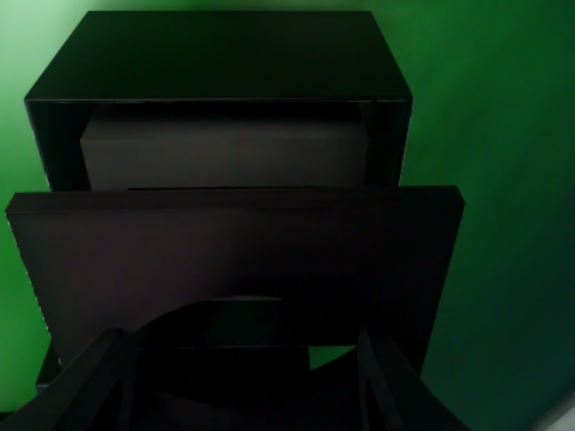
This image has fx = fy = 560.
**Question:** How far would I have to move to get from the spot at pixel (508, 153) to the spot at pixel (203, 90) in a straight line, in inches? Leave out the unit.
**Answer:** 6

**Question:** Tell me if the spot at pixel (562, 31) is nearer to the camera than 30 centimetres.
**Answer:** yes

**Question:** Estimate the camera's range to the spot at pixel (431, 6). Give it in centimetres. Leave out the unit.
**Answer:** 19

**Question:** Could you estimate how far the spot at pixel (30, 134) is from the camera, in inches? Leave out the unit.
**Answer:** 8

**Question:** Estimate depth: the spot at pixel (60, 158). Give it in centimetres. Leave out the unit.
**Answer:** 15

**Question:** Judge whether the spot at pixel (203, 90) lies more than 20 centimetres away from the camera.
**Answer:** no

